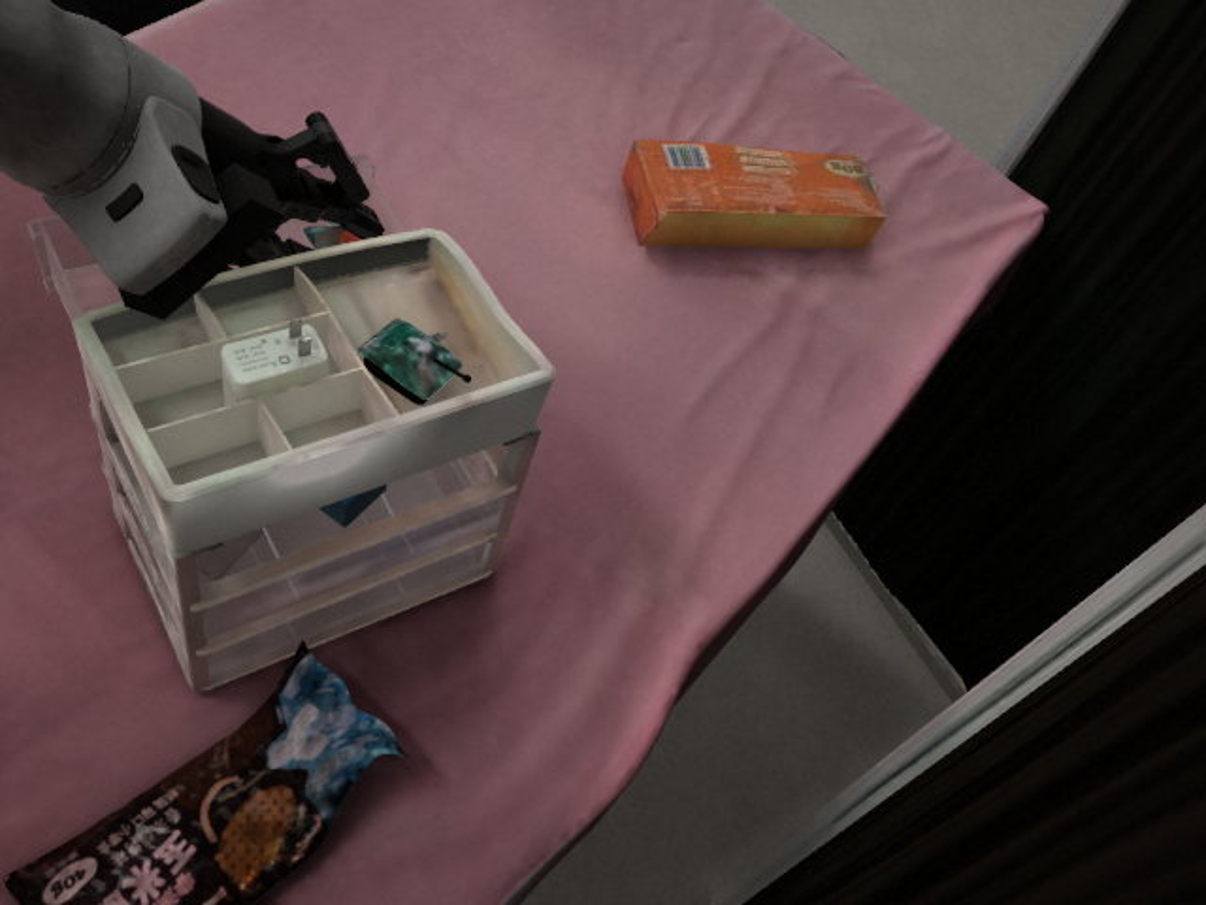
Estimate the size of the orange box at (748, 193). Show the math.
True span ~ 23.8 cm
Opposite edges: (625, 193), (876, 195)
Apparent span = sqrt((876 - 625)**2 + (195 - 193)**2) = 251 px
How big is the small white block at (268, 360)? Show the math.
True span ~ 5.2 cm
Opposite edges: (222, 374), (321, 345)
Apparent span = sqrt((321 - 222)**2 + (374 - 345)**2) = 103 px
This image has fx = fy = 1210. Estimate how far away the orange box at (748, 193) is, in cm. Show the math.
Distance = focal length * true span / apparent span = 1210 * 23.8 / 251 = 114.7 cm
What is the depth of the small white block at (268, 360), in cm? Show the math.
Distance = focal length * true span / apparent span = 1210 * 5.2 / 103 = 61.1 cm
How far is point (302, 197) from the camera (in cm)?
71.4
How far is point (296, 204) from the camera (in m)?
0.70
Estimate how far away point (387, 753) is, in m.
0.74
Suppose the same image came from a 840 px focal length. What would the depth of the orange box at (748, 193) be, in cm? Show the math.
Distance = focal length * true span / apparent span = 840 * 23.8 / 251 = 79.6 cm
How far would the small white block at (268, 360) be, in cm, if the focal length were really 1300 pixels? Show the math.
Distance = focal length * true span / apparent span = 1300 * 5.2 / 103 = 65.6 cm
